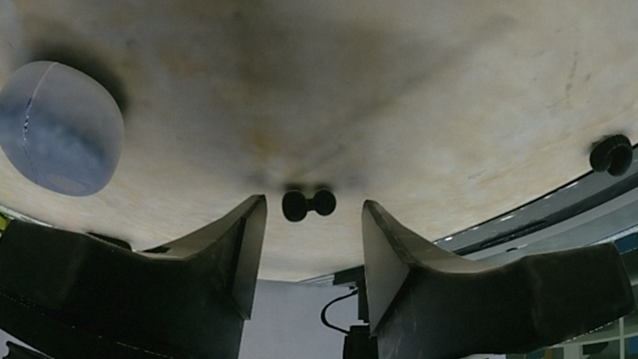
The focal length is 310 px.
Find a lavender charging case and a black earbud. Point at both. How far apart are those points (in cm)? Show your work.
Lavender charging case: pixel (37, 136), depth ≈ 6.0 cm
Black earbud: pixel (321, 206), depth ≈ 14.4 cm
Difference across the image ≈ 8.2 cm
Depth difference = 14.4 − 6.0 = 8.4 cm
Total distance = √(difference across the image² + depth difference²) = √(8.2² + 8.4²) = 11.7 cm
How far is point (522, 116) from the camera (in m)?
0.09
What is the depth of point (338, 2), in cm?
6.1
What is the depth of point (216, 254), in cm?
8.3
